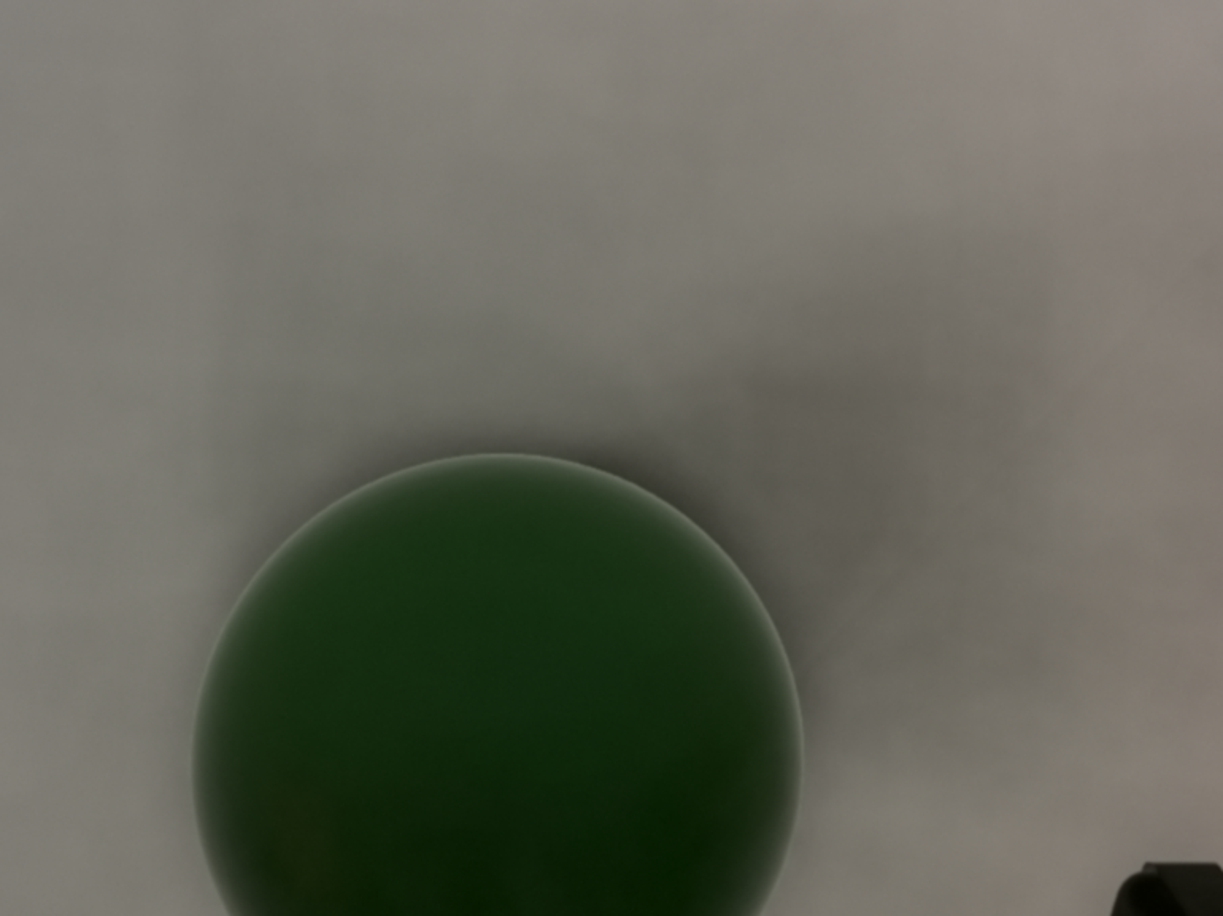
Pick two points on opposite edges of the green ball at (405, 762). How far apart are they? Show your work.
Actual size ≈ 4.1 cm
Edge pixels: (189, 762), (803, 762)
Size in pixels = 803 - 189 = 614 px
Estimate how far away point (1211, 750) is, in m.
0.13
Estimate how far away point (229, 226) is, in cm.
11.9
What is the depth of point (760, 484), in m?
0.12
